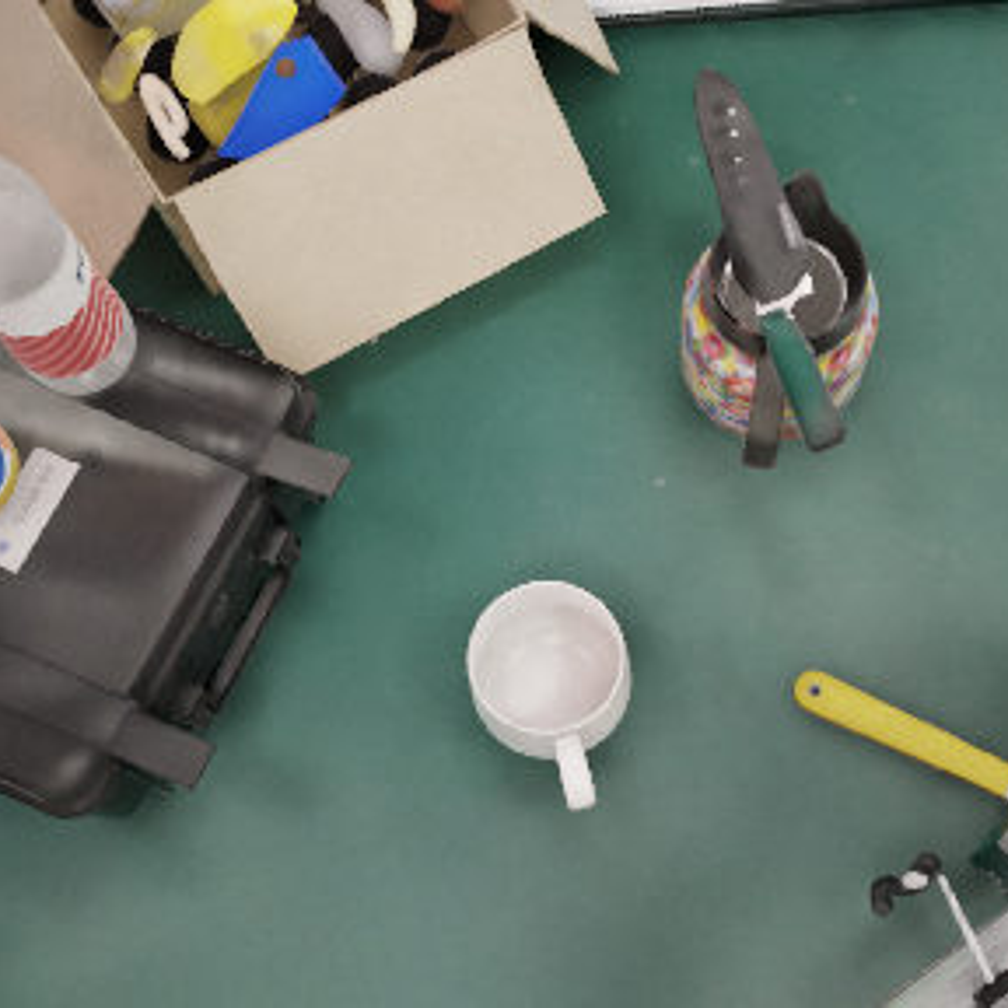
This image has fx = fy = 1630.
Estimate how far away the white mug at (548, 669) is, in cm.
91.4
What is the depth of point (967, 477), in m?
1.029
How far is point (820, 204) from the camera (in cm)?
94.7
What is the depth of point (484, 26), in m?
1.084
